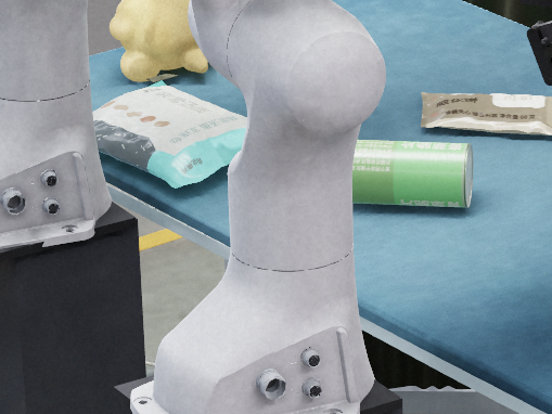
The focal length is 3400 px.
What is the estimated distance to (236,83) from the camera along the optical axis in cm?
296.1

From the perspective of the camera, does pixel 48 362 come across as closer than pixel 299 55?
No

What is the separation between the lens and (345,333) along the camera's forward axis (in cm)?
301.6

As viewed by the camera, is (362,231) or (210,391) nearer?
(210,391)

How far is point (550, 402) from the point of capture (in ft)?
10.05

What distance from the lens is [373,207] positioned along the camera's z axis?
11.413 feet

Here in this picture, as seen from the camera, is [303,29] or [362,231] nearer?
[303,29]

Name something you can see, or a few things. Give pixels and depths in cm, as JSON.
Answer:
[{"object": "green snack can", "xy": [396, 160], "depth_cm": 344.5}]

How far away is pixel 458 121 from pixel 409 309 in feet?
1.46

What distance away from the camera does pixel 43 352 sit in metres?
3.47

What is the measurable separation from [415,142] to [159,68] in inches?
18.22

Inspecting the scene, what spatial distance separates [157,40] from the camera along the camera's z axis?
149.41 inches

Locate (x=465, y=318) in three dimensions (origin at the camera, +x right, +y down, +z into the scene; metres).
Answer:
(0.180, 0.105, 3.227)

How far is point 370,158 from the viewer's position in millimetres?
3450

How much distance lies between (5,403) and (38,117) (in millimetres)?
321

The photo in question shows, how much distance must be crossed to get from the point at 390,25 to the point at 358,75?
1.11 metres

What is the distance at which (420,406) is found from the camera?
4.42 m

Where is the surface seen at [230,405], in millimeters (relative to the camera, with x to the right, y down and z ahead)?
(-40, 175, 3003)
